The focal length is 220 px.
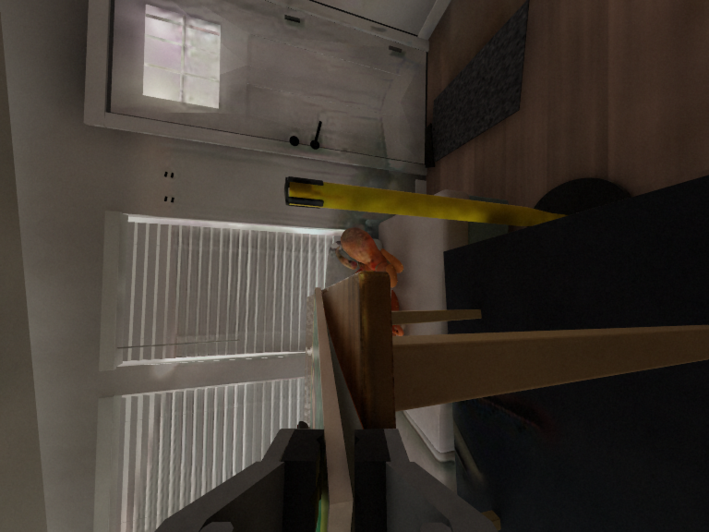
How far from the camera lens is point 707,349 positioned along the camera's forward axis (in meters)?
0.208

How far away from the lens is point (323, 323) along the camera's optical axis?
14.9cm

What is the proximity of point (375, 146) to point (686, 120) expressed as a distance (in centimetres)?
137.0

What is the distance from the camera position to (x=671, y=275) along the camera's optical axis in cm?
30.7

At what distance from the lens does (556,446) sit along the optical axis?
17.14 inches

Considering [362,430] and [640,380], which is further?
[640,380]

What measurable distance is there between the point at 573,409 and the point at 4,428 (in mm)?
2166

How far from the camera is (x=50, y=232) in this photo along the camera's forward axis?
114.6 centimetres

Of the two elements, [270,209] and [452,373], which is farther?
[270,209]

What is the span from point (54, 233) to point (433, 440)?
2.112 metres

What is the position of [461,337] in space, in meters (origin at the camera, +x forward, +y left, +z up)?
(0.165, -0.081, -0.054)

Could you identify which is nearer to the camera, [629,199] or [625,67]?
[629,199]

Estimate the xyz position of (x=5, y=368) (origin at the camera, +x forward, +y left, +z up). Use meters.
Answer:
(1.019, 1.640, -0.483)

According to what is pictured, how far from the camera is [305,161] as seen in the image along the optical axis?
4.896 ft

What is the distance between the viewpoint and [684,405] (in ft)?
0.963

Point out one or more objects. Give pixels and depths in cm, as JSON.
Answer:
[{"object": "yellow stanchion post", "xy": [438, 207], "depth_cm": 61.4}]

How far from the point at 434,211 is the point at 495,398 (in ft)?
1.719

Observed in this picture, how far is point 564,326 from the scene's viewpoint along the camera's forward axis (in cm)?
42.7
